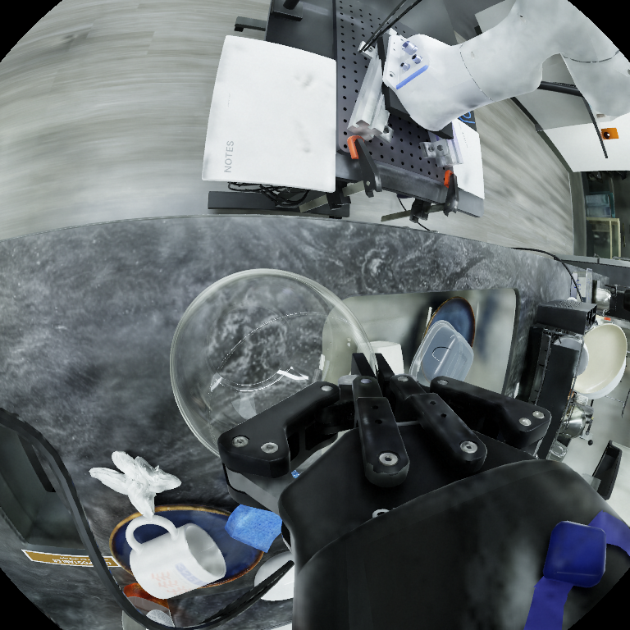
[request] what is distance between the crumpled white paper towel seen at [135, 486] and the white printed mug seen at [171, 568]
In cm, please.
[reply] 10.8 cm
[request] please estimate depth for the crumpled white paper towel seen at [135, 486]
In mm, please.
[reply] 205 mm
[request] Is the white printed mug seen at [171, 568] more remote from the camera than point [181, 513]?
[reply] No
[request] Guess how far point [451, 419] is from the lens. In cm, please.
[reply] 8.0 cm
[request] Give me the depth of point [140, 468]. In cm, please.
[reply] 21.7 cm
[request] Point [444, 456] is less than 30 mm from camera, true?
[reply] No
